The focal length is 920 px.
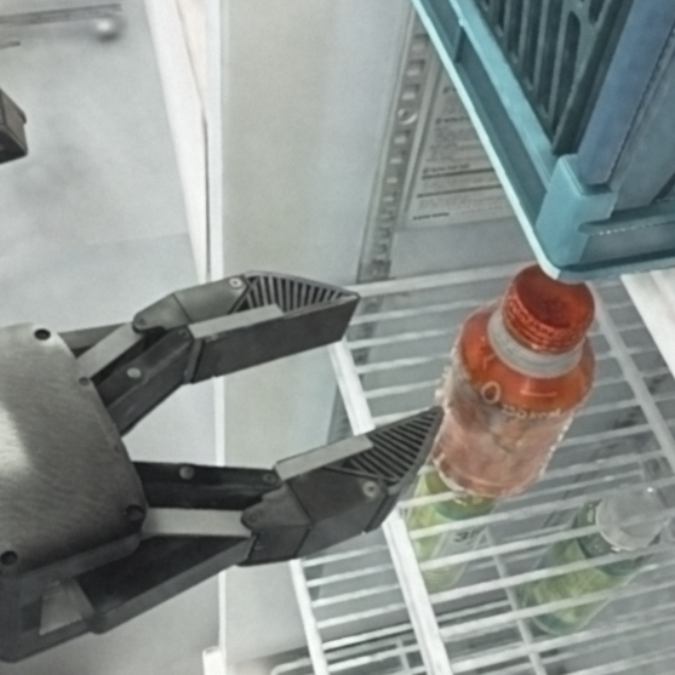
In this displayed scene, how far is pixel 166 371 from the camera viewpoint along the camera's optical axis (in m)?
0.315

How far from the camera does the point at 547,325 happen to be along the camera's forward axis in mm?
374

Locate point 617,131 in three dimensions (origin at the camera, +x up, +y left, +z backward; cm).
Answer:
(3.5, -4.8, -15.7)

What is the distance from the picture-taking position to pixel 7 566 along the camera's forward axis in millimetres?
233

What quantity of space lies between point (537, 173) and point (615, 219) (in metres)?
0.020

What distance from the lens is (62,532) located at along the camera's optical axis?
0.243 meters

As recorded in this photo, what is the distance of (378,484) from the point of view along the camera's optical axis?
0.300 m

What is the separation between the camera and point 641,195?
0.174 meters

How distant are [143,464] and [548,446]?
0.225 m

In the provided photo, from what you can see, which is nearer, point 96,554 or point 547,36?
point 547,36

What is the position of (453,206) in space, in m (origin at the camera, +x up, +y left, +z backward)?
(0.074, -0.066, -0.522)

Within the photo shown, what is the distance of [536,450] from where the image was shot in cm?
43.2

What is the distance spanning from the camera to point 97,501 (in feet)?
0.827

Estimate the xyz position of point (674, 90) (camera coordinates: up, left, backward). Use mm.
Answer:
(41, -56, -154)

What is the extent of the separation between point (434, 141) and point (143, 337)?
219 mm

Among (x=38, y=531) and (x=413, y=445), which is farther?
(x=413, y=445)

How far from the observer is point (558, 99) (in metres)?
0.186

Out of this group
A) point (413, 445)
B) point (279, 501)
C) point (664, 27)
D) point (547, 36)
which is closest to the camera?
point (664, 27)

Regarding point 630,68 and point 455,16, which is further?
point 455,16

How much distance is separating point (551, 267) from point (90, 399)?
0.492 ft

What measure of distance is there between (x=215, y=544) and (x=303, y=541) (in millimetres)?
31

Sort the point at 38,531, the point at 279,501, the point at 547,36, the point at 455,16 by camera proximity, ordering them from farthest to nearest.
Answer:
the point at 279,501
the point at 38,531
the point at 455,16
the point at 547,36

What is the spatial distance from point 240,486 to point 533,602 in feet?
1.584
